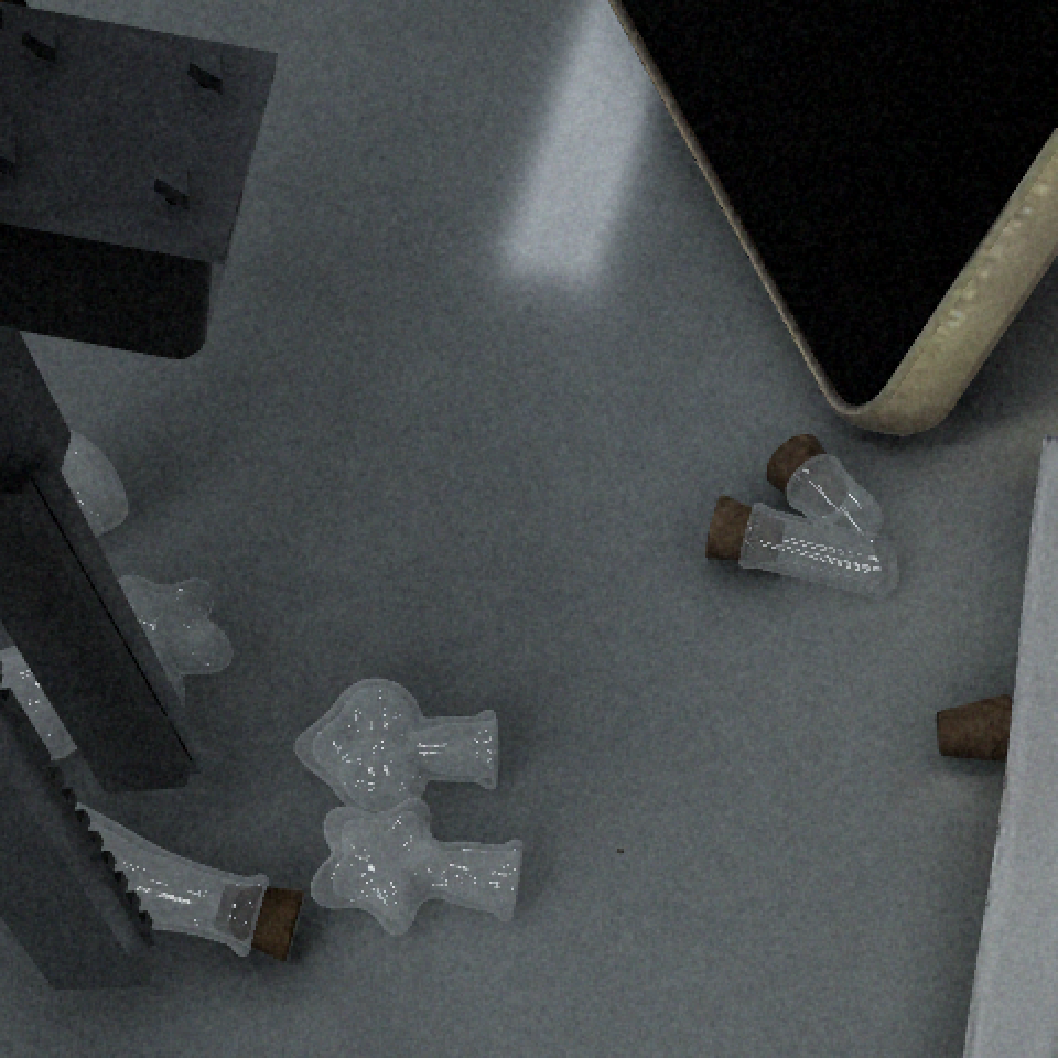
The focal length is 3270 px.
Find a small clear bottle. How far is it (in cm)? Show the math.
Position in the image: (386, 871)
Endpoints: (333, 851), (517, 891)
Span in pixels = sqrt((517 - 333)^2 + (891 - 851)^2) = 188 px
Real span ≈ 2.3 cm
Depth = focal length * real span / span in pixels = 3270 * 2.3 / 188 = 40.0 cm
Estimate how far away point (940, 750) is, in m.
0.426
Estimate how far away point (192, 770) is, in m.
0.403
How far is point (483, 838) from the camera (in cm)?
41.6
